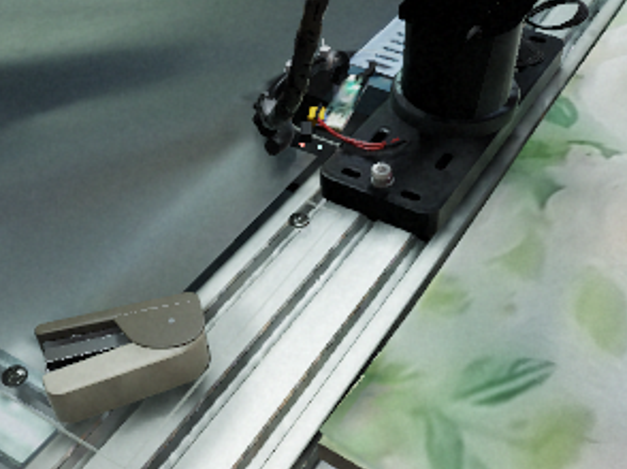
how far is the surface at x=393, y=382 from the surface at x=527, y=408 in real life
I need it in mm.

57

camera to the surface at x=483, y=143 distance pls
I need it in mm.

434

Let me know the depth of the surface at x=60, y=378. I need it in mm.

315

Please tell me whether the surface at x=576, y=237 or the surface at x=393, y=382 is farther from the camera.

surface at x=576, y=237

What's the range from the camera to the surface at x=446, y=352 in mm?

352

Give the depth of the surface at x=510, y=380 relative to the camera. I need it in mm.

341

